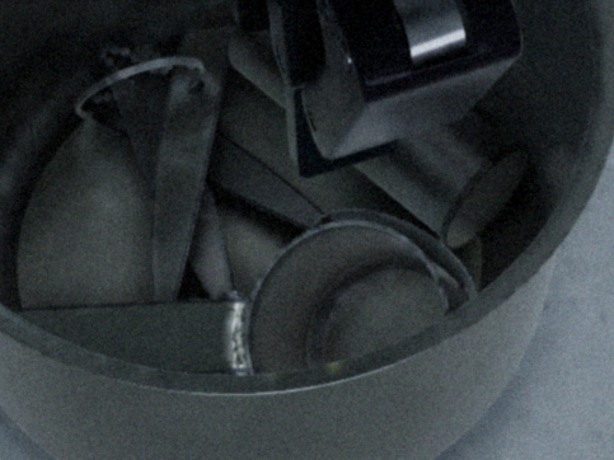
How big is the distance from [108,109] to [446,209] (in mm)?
104

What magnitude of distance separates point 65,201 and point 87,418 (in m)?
0.107

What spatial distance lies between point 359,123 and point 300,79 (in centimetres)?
4.6

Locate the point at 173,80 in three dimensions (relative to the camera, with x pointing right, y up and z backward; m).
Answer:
(-0.037, 0.041, -0.560)

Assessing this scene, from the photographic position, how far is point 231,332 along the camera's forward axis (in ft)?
1.646

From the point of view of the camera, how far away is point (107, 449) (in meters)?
0.472

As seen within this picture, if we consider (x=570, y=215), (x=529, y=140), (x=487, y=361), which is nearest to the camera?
(x=570, y=215)

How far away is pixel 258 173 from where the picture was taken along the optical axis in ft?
1.800

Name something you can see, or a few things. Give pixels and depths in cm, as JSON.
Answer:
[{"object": "measuring spoons", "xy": [160, 115], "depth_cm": 55.9}]

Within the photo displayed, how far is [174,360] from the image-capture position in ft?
1.664

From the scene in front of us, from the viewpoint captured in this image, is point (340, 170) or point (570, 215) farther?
point (340, 170)

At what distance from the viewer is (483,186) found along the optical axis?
0.523m

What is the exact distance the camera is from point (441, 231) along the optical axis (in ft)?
1.723

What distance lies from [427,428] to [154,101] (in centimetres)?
13.6

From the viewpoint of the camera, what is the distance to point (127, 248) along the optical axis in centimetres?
54.5

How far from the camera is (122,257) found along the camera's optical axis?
543 mm

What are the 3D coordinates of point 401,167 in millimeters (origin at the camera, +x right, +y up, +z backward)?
(24, 16, -527)

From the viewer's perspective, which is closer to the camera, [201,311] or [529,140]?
[201,311]
